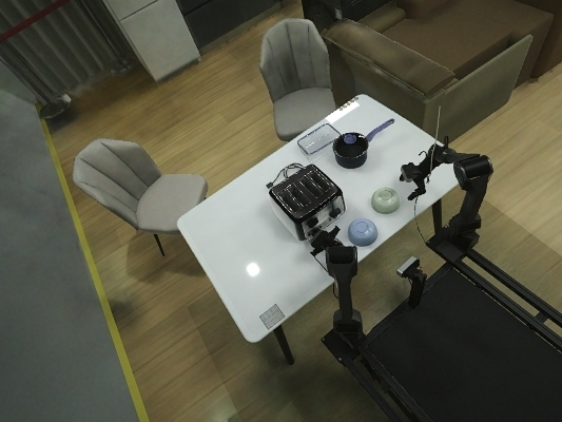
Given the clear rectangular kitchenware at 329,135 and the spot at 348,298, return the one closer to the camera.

the spot at 348,298

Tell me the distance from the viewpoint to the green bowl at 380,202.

157 cm

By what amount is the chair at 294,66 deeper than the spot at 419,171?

104 cm

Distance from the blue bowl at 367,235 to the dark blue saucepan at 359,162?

40 cm

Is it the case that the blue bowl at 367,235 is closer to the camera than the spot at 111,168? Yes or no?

yes

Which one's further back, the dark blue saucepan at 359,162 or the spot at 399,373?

the dark blue saucepan at 359,162

